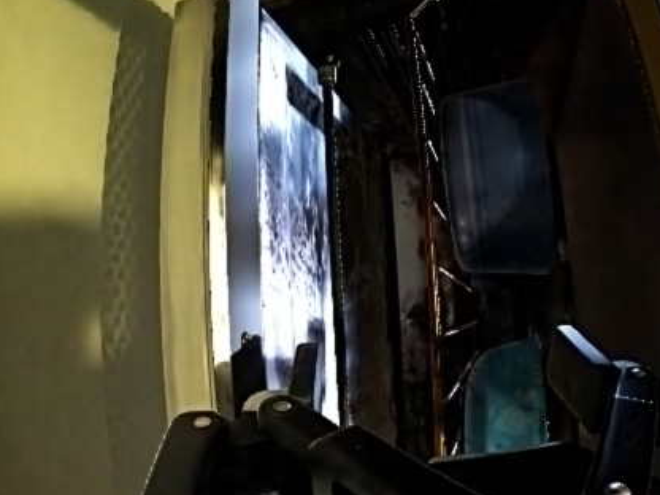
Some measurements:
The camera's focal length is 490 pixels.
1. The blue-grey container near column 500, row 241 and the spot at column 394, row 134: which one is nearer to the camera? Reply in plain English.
It looks like the blue-grey container near column 500, row 241 is nearer.
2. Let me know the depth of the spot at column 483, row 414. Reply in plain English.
Approximately 20.4cm.
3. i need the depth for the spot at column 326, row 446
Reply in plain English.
Approximately 8.6cm.
